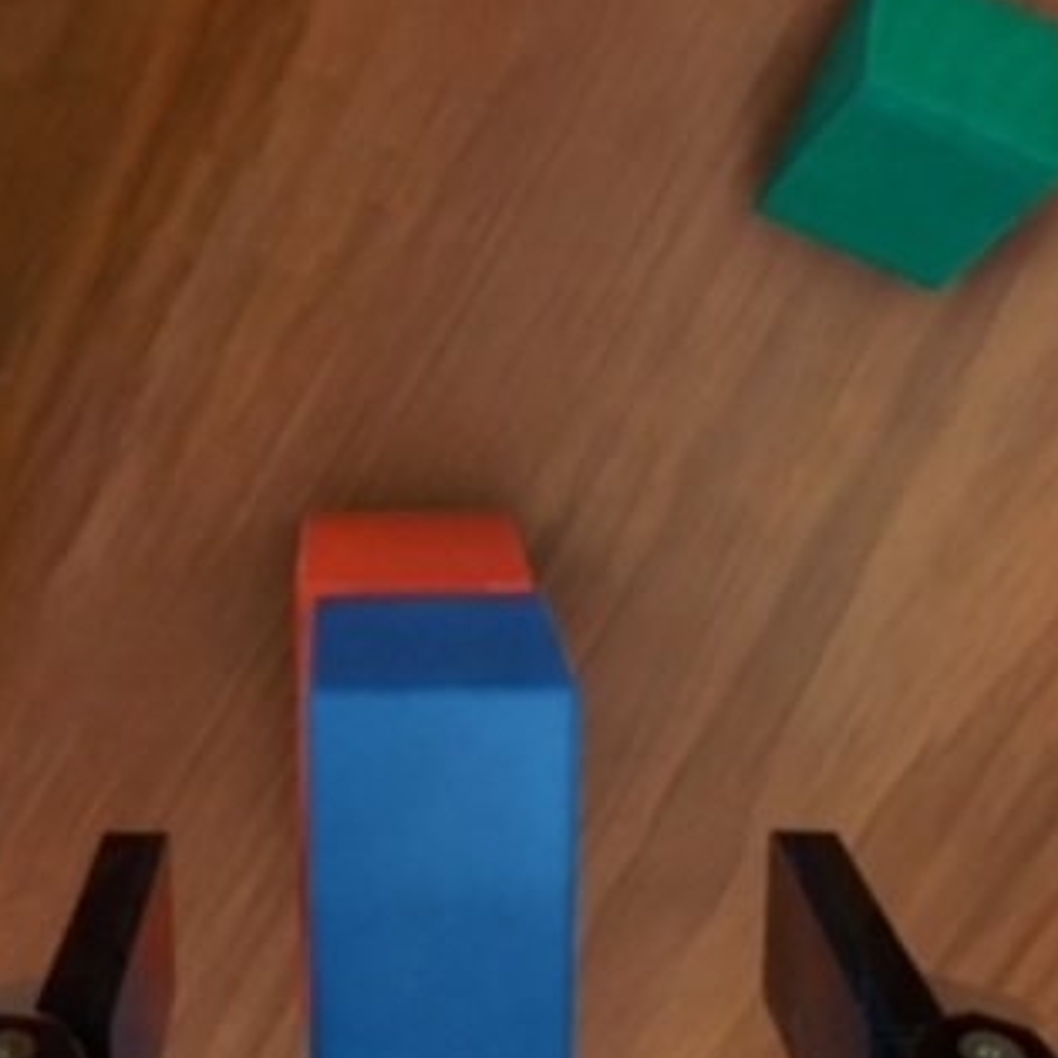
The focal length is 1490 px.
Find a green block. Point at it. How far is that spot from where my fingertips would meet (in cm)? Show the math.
Where the fingertips would meet: pixel (468, 872), depth ~ 17.6 cm
Green block: pixel (904, 82), depth ~ 18.4 cm
Ahead = object depth - fingertip depth = 18.4 - 17.6 = 0.8 cm
Right of the fingertips ~ 5.4 cm
Down from the fingertips ~ -9.5 cm
Distance = sqrt(ahead**2 + right**2 + down**2) = sqrt(0.8**2 + 5.4**2 + (-9.5)**2) = 11.0 cm
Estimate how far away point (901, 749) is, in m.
0.220
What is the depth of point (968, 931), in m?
0.226
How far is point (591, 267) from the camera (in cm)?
20.6
